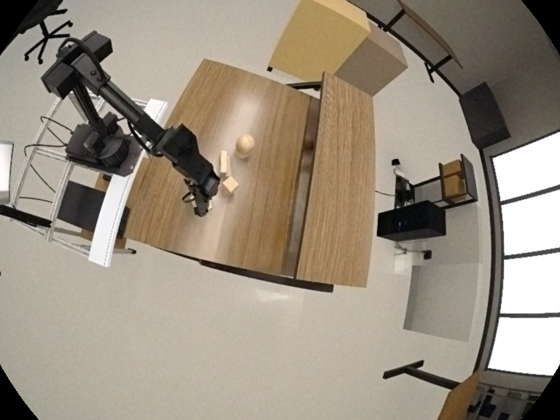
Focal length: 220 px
Which is further into the scene, point [466, 338] or point [64, 93]? Answer: point [466, 338]
Estimate the distance that separates point [340, 88] and point [64, 93]. Measure in inches. Answer: 27.6 inches
Quick sanity check: point [230, 158] more than 43 inches out from the camera? Answer: no
Does point [472, 286] appear deeper in the image than point [51, 214]? Answer: yes
Is point [94, 57] more distant from the camera than 3 inches? Answer: yes
Tell me the distance between the camera and point [340, 88]. Measure in inches. Answer: 24.2 inches
Estimate how far point [51, 214] lies from point [94, 57] in the physical scene. Measure in inches. Answer: 20.4 inches
